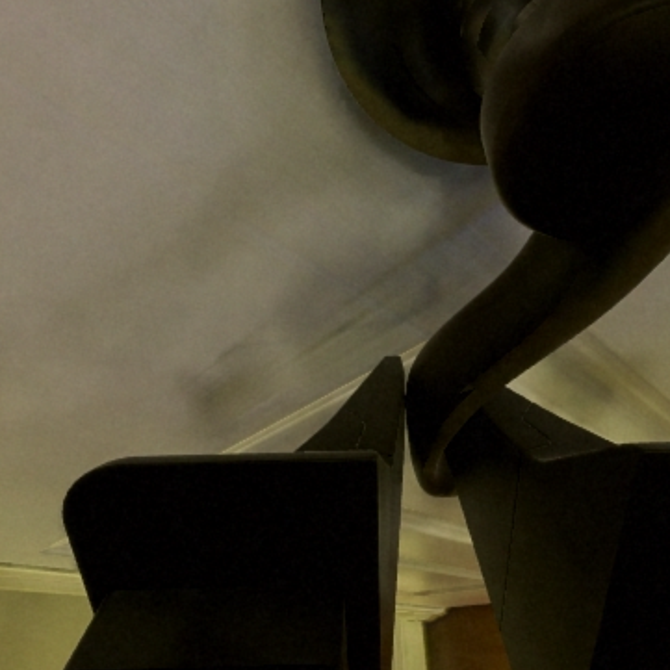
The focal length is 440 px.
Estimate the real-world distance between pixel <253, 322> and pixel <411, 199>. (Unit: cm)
Roughly 7.3 centimeters.
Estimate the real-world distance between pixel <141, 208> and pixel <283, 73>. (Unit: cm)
Roughly 5.4 centimeters.
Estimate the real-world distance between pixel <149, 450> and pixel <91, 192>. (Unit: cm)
Roughly 18.2 centimeters.
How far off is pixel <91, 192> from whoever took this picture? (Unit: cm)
It's roughly 11.3 centimeters from the lens.
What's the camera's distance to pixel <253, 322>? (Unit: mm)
The camera is 155 millimeters from pixel <253, 322>.
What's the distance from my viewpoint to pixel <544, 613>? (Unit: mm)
59 millimeters from the camera.
